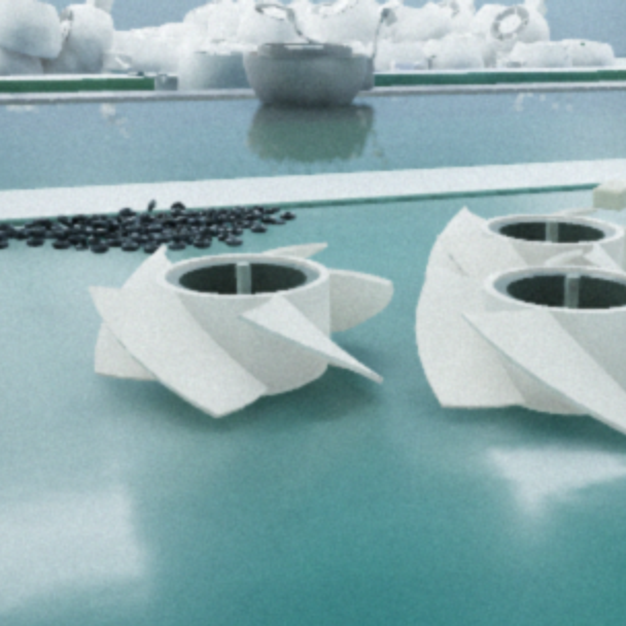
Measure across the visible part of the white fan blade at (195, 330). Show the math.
True size ≈ 4.0 cm
Edge pixels: (98, 332), (349, 329)
Size in the image = √((349 - 98)² + (332 - 329)²) = 251 px
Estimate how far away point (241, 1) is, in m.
1.099
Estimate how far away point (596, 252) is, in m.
0.172
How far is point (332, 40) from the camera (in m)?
1.064
